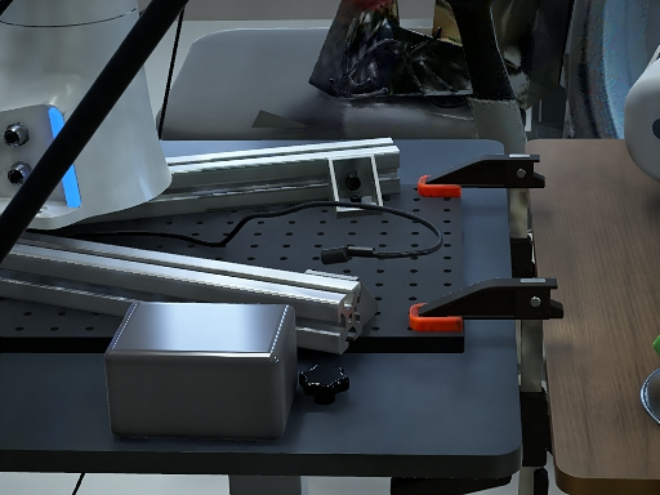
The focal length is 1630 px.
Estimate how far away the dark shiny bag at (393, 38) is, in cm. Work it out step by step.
Real span ≈ 12.3 cm
Endpoints: (389, 95), (397, 4)
Span in the image = √((397 − 389)² + (95 − 4)²) = 91 px
Distance = focal length × real span ÷ span in the image = 1630 × 12.3 ÷ 91 = 220.3 cm
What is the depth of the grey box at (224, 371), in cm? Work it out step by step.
Real span ≈ 12.7 cm
Endpoints: (104, 368), (297, 373)
Span in the image = √((297 − 104)² + (373 − 368)²) = 193 px
Distance = focal length × real span ÷ span in the image = 1630 × 12.7 ÷ 193 = 107.3 cm
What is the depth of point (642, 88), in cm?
133.0
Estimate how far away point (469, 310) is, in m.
1.136
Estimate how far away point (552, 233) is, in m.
1.338
